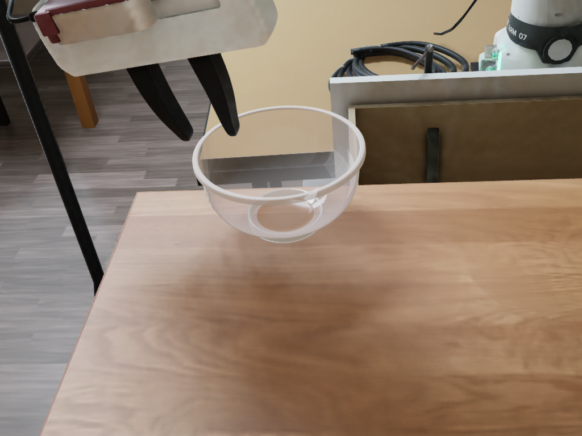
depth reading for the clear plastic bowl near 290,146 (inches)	26.6
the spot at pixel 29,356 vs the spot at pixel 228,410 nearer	spot at pixel 228,410
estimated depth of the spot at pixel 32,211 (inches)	87.8
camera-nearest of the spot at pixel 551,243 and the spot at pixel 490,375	spot at pixel 490,375
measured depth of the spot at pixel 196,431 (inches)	18.3
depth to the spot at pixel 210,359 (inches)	20.3
